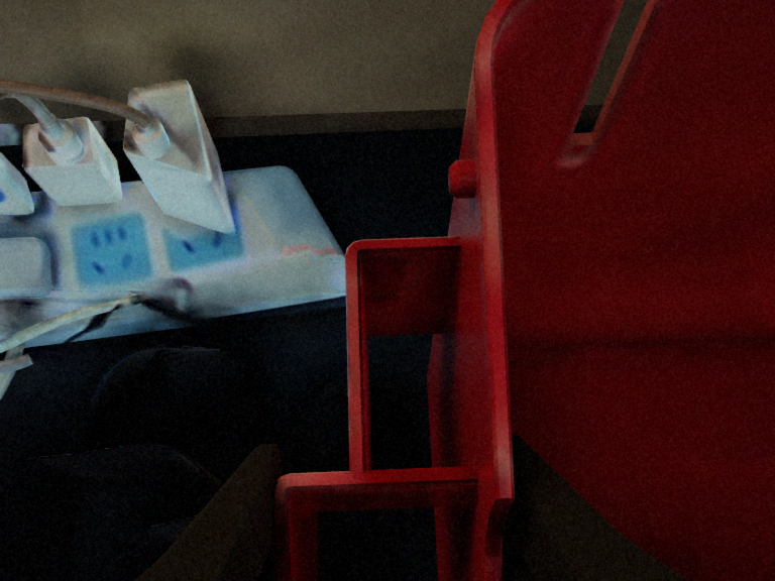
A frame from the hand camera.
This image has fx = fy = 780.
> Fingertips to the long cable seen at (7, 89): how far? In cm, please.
approximately 21.3 centimetres
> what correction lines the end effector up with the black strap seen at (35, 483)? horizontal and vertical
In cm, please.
left by 14.5 centimetres, then down by 15.8 centimetres
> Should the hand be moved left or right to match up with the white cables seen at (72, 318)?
left
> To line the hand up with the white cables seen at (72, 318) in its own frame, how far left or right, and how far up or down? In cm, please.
left by 13.0 centimetres, then down by 10.0 centimetres
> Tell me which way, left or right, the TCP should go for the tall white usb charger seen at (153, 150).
left
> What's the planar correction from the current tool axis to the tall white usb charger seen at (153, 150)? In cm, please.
left by 8.4 centimetres, then down by 2.5 centimetres
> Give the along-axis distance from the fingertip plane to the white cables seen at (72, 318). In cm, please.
approximately 20.3 centimetres
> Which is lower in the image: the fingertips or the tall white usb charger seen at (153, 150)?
the fingertips
